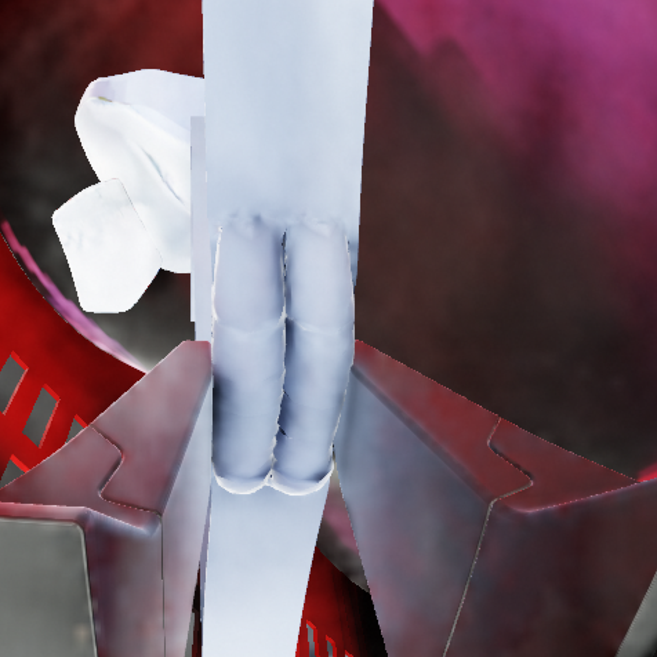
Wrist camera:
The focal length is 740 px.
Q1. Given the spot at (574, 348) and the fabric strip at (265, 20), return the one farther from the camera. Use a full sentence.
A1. Between the spot at (574, 348) and the fabric strip at (265, 20), the greater distance from the camera belongs to the spot at (574, 348).

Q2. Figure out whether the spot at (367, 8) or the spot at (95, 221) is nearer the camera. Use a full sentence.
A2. Of the spot at (95, 221) and the spot at (367, 8), the lower depth value goes to the spot at (367, 8).

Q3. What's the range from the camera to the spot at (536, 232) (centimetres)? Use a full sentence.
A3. The picture puts the spot at (536, 232) at a depth of 22.1 cm.

